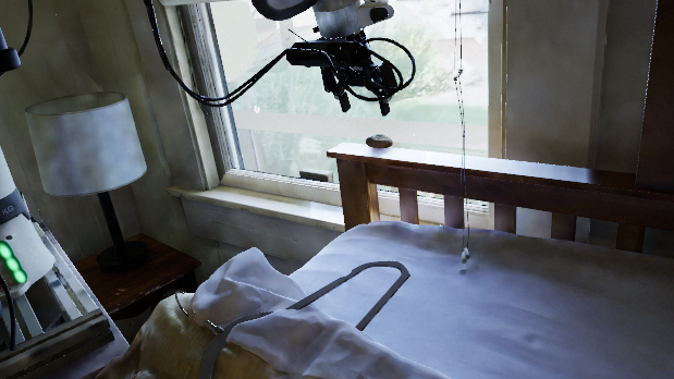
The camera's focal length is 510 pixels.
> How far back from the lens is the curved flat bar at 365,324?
Approximately 612 millimeters.
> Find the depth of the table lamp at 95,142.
Approximately 1305 millimeters.
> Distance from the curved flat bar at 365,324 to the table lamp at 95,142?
Approximately 997 millimeters.
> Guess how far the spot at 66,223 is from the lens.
Approximately 1642 millimeters.
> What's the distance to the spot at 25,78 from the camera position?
Approximately 1484 millimeters.
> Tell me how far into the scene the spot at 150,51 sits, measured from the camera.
Approximately 1428 millimeters.
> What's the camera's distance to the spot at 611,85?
Approximately 824 millimeters.
